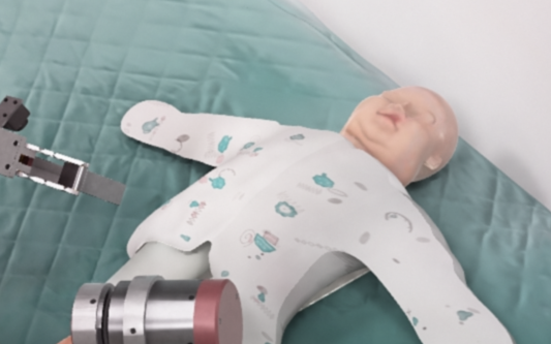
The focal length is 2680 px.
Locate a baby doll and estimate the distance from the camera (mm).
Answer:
[296, 222], 2621 mm

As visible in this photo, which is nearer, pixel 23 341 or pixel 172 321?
pixel 172 321

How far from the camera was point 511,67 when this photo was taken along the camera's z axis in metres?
2.778

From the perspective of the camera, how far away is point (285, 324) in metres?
2.609

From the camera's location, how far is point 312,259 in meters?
2.618

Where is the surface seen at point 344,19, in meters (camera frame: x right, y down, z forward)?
(0.078, -0.173, 3.024)

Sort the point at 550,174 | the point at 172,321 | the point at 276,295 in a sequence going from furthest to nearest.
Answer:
the point at 550,174 → the point at 276,295 → the point at 172,321

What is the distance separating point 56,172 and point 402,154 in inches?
14.28

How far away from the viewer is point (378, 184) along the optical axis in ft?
8.804

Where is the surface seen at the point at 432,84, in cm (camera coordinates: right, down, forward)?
(17.1, -9.6, 292.0)

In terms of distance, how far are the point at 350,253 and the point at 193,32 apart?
18.50 inches

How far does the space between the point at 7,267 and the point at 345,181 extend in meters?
0.355

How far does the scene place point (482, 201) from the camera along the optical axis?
2794 mm

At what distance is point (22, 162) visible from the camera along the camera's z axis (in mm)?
2493

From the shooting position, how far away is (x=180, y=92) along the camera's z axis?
2920mm

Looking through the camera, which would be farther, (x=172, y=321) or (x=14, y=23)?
(x=14, y=23)

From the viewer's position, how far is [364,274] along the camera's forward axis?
2702 millimetres

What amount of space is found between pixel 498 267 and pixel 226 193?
0.953ft
